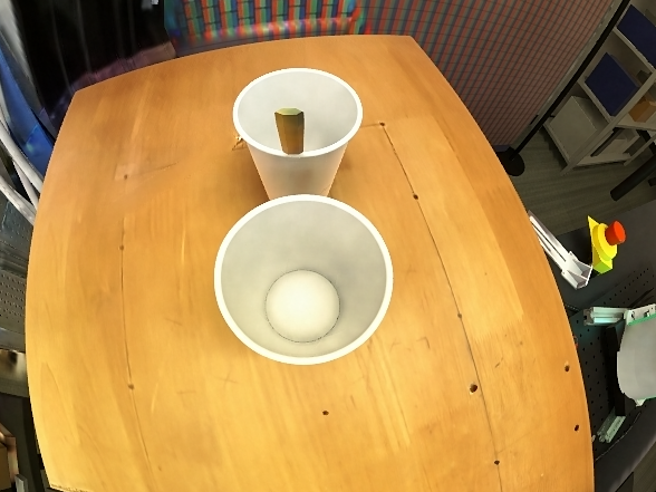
1. Looking at this photo, is the yellow pencil near 290,132 farther from the camera than the emergency stop button near 608,246?
No.
2. I'd like the distance from the camera to the white bracket near 576,273.
40.1 cm.
3. Distance to pixel 610,311 exceeds distance to the white cup near 333,271 by how much?
12.3 cm.
4. Estimate how far from the lens pixel 495,405 is.
22.6 cm.
5. How much is the distance from pixel 335,455 to the white bracket near 576,273?
48.4 cm.
6. distance camera pixel 162,104
31.8 cm.
7. distance from camera to pixel 335,455?
20.5 cm.
